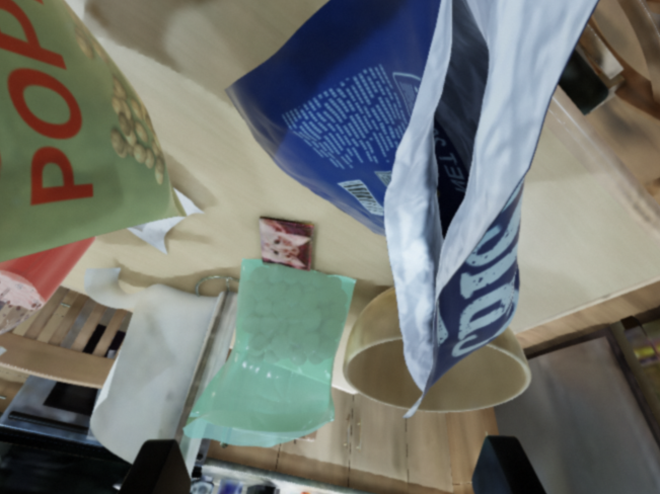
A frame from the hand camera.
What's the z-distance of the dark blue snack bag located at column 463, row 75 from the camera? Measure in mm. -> The dark blue snack bag located at column 463, row 75 sits about 169 millimeters away.
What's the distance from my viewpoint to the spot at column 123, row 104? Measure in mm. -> Approximately 190 millimeters.
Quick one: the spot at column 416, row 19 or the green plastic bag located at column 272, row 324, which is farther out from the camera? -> The green plastic bag located at column 272, row 324 sits farther back.
